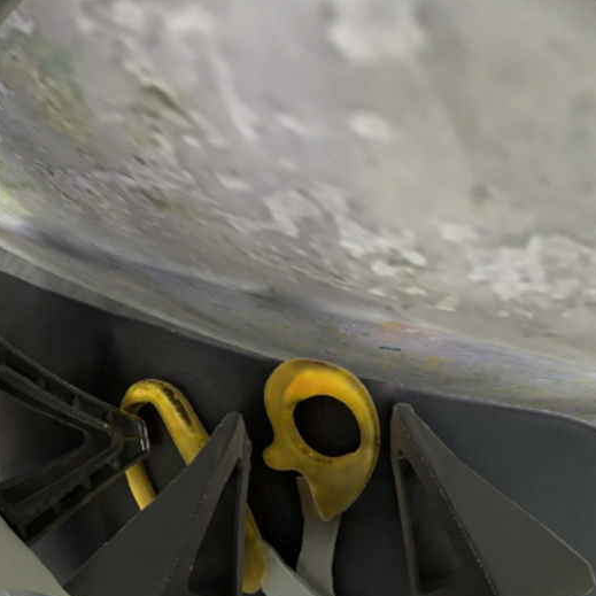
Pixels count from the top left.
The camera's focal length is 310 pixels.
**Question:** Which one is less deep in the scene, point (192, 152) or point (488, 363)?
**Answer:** Looks like point (192, 152).

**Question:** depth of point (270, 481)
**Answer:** It's roughly 100 mm from the lens.

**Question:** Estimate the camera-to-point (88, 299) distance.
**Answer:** Its depth is about 1006 mm.

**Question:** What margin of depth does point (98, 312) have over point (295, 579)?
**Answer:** Estimated 53 mm.

